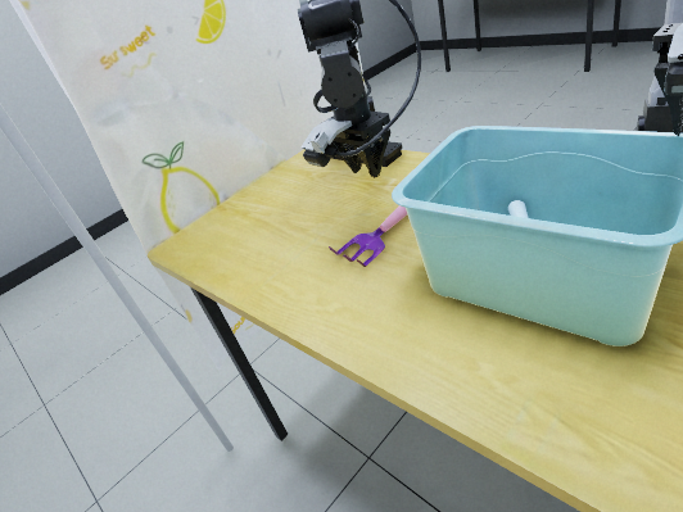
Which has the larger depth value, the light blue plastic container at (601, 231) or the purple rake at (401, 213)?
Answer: purple rake
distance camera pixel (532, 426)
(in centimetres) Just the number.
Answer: 49.3
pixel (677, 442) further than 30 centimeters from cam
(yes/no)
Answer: yes
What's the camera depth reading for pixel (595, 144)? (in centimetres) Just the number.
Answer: 60.5
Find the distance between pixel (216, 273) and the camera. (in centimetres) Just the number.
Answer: 87.6
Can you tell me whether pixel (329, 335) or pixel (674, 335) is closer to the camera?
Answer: pixel (674, 335)
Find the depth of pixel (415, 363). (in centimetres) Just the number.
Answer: 59.5
